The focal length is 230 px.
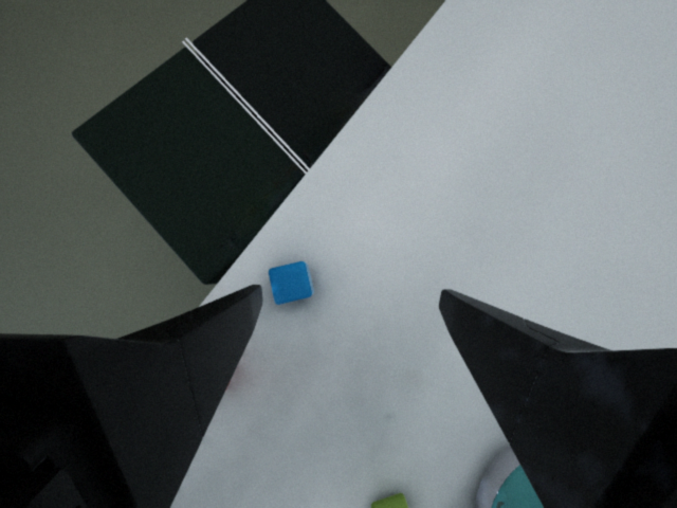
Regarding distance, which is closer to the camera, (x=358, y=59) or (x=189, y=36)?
(x=358, y=59)

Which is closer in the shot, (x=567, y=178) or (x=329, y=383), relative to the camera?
(x=329, y=383)

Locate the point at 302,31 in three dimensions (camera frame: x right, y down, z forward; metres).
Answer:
(-0.087, -0.529, 0.547)

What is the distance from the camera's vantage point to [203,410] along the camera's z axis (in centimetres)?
7.1

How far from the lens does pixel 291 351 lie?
17.9 centimetres

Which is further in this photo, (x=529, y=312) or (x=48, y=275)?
(x=48, y=275)

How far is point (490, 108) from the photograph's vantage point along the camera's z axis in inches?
8.03

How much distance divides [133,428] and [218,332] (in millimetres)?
29

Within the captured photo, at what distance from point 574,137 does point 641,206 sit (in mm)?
83

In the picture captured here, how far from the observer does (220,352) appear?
77mm

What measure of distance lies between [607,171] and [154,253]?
1.191 metres

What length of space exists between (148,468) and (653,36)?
1.490 feet

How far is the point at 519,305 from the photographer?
189mm

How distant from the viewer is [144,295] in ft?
2.921

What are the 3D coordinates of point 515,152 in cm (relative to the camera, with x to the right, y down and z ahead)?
(15.5, -8.8, 20.1)

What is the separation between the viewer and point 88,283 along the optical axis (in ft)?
2.912

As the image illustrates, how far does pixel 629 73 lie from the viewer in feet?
0.696
